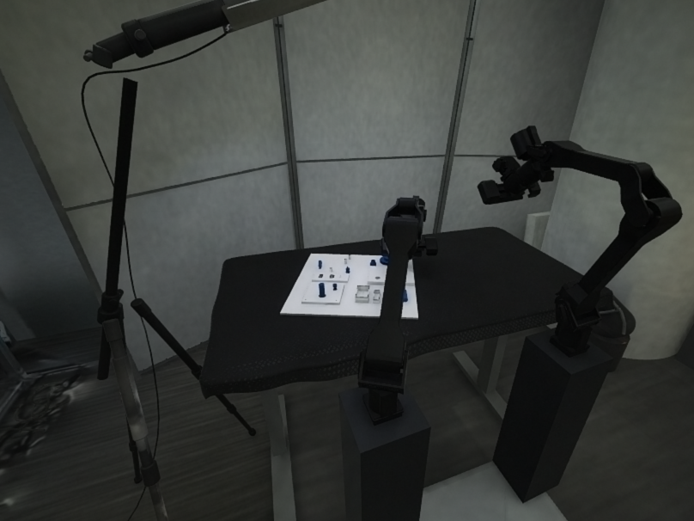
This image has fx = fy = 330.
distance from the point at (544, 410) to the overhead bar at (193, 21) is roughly 1.125 m
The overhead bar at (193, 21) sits 0.628 m from the camera.
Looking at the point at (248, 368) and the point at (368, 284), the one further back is the point at (368, 284).
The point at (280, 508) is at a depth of 1.161 m.
